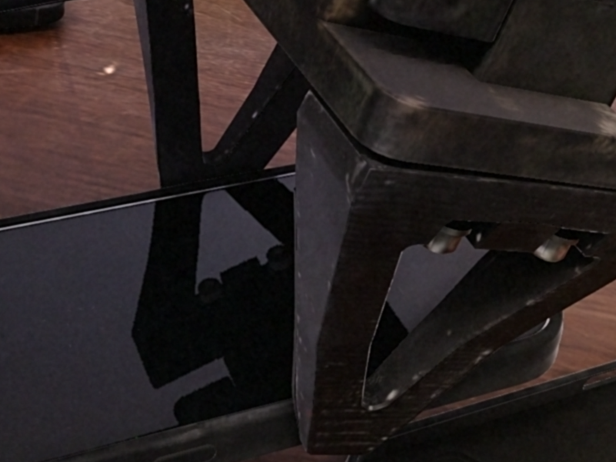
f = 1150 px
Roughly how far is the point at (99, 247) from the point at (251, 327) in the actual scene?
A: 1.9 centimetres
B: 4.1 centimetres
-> B
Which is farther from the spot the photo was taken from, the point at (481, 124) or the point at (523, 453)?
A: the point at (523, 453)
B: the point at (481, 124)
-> A
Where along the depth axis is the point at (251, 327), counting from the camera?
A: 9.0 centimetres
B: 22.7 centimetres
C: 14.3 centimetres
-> B
